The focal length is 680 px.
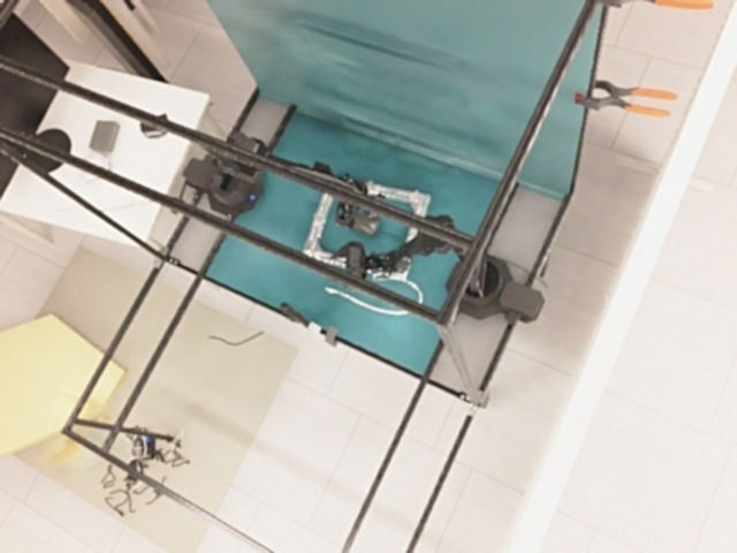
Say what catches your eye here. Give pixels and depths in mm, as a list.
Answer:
- box (105, 135): 2616 mm

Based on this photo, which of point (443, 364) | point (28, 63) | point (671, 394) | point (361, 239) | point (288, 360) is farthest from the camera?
point (288, 360)

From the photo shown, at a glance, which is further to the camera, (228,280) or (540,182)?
(228,280)

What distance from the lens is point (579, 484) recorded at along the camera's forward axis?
259.3 centimetres

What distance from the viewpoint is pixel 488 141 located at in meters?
2.10

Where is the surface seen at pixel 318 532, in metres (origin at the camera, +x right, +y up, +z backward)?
(-0.201, -1.029, -2.730)

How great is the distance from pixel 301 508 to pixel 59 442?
118.0 centimetres

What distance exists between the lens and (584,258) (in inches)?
112.56

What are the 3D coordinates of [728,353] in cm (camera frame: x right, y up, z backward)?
(139.2, -29.6, -263.1)

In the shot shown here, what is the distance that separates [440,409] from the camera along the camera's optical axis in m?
2.79

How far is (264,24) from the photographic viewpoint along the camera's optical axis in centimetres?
207.0

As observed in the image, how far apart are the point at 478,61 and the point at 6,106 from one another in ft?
5.58

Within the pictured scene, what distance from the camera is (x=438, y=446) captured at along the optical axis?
2.74 metres

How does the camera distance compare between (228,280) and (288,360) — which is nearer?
(228,280)

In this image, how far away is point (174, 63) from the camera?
3629 millimetres

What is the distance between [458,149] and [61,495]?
2.29 metres

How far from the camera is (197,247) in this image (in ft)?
7.89

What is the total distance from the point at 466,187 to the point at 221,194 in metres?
0.83
